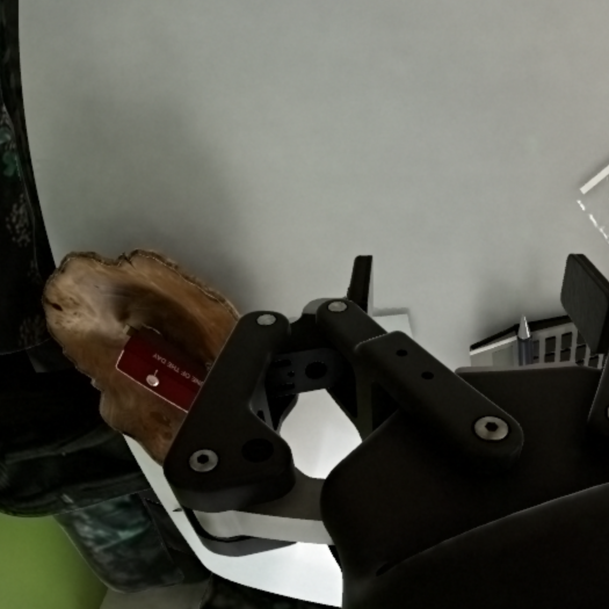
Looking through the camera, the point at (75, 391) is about 81.0 cm away.
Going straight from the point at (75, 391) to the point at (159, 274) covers 62.5 cm.
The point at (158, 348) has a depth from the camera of 41.6 cm.
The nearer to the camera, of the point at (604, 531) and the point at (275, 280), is the point at (604, 531).
